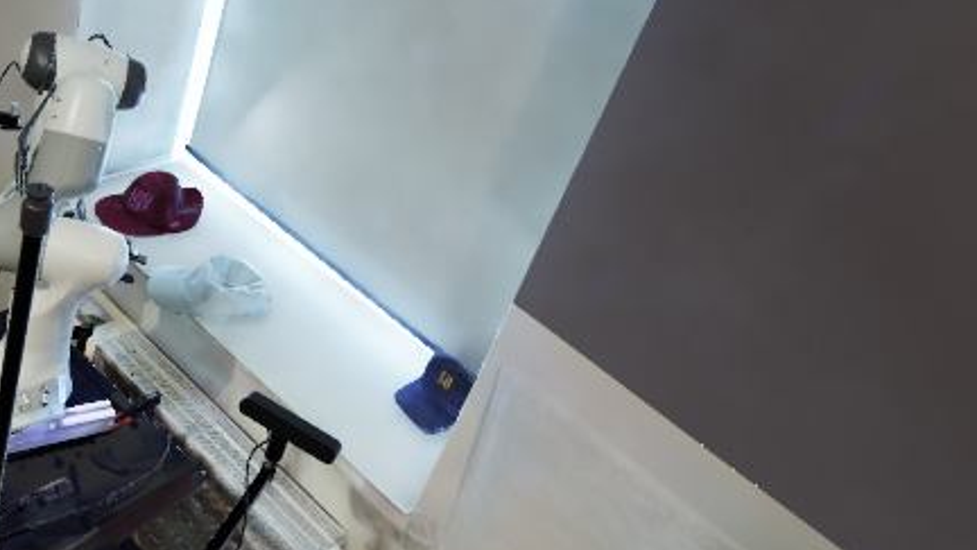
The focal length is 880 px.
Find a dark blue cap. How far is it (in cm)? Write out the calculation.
Pixel: (448, 388)
Opposite edges: (412, 423), (463, 369)
Size in the image = √((463 − 412)² + (423 − 369)²) = 74 px
True size ≈ 16.8 cm
Distance = focal length × true size ÷ size in the image = 880 × 16.8 ÷ 74 = 199.8 cm
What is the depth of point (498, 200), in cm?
192.8
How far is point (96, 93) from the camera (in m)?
1.49
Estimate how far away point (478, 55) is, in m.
1.89
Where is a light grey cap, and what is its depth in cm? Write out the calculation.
Pixel: (245, 290)
Opposite edges: (149, 293), (268, 283)
Size in the image = √((268 − 149)² + (293 − 283)²) = 119 px
True size ≈ 27.6 cm
Distance = focal length × true size ÷ size in the image = 880 × 27.6 ÷ 119 = 204.1 cm
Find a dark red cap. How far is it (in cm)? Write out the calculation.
Pixel: (157, 193)
Opposite edges: (95, 203), (203, 203)
Size in the image = 203 − 95 = 108 px
True size ≈ 27.2 cm
Distance = focal length × true size ÷ size in the image = 880 × 27.2 ÷ 108 = 221.6 cm
